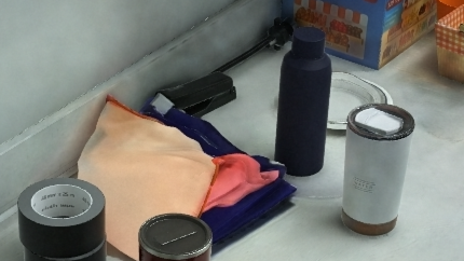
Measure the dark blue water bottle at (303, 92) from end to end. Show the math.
True span ≈ 22.3 cm
Endpoints: (296, 176), (310, 27)
Span in the image = sqrt((310 - 296)^2 + (176 - 27)^2) = 150 px
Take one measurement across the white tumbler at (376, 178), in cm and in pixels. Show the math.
True span ≈ 8.0 cm
Endpoints: (344, 175), (404, 182)
Span in the image = sqrt((404 - 344)^2 + (182 - 175)^2) = 60 px
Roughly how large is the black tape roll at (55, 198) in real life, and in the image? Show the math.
True span ≈ 11.1 cm
Endpoints: (18, 218), (105, 218)
Span in the image = 105 - 18 = 87 px
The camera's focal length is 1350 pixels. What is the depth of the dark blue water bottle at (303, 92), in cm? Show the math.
Distance from the camera = focal length * true span / span in the image = 1350 * 22.3 / 150 = 200.7 cm
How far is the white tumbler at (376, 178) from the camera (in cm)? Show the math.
Distance from the camera = focal length * true span / span in the image = 1350 * 8.0 / 60 = 180.0 cm
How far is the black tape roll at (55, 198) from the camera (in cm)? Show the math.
Distance from the camera = focal length * true span / span in the image = 1350 * 11.1 / 87 = 172.2 cm
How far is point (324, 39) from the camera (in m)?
1.864
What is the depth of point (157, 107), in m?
2.013
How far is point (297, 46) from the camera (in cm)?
186.7
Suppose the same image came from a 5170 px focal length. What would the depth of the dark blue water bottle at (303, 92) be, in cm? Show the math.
Distance from the camera = focal length * true span / span in the image = 5170 * 22.3 / 150 = 768.6 cm
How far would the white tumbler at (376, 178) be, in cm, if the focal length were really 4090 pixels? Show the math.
Distance from the camera = focal length * true span / span in the image = 4090 * 8.0 / 60 = 545.3 cm
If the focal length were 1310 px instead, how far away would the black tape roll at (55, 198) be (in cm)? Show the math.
Distance from the camera = focal length * true span / span in the image = 1310 * 11.1 / 87 = 167.1 cm
